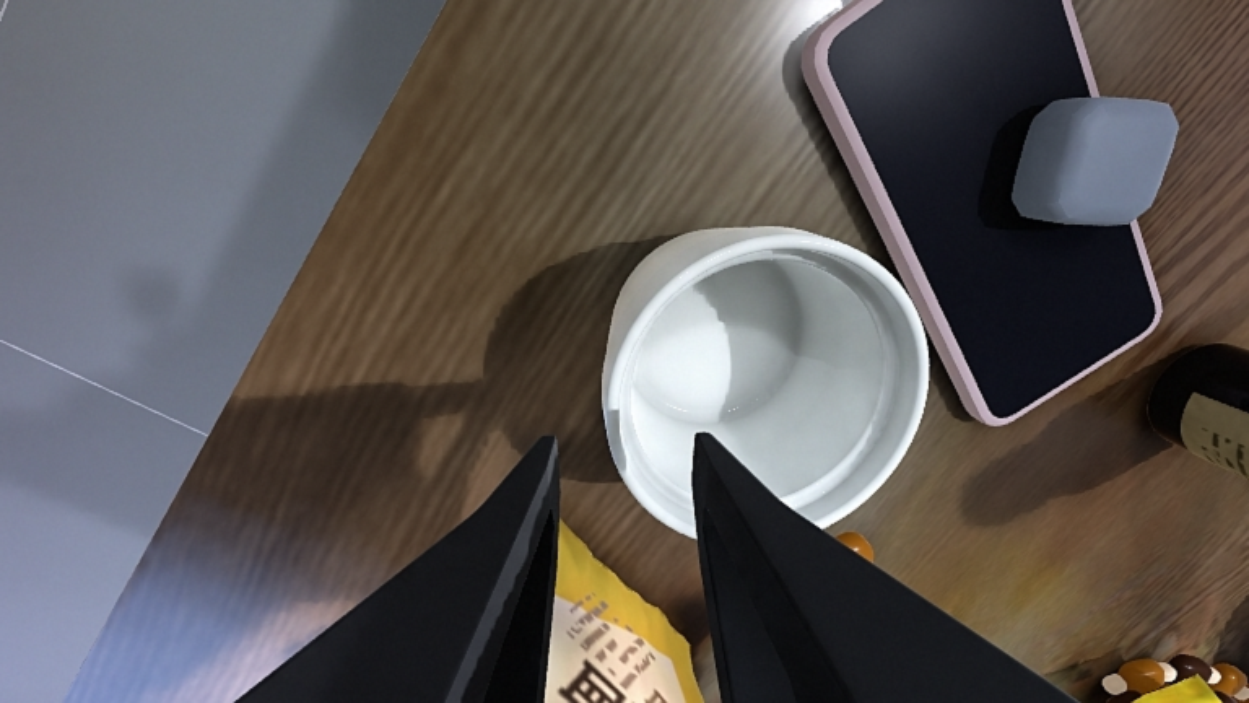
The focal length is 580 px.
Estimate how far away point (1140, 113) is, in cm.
16.2
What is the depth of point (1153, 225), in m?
0.211
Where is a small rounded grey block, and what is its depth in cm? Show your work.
Pixel: (1061, 163)
Opposite edges: (1090, 224), (1100, 97)
Apparent size = √((1100 − 1090)² + (224 − 97)²) = 127 px
True size ≈ 3.5 cm
Distance = focal length × true size ÷ apparent size = 580 × 3.5 ÷ 127 = 16.0 cm
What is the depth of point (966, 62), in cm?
17.2
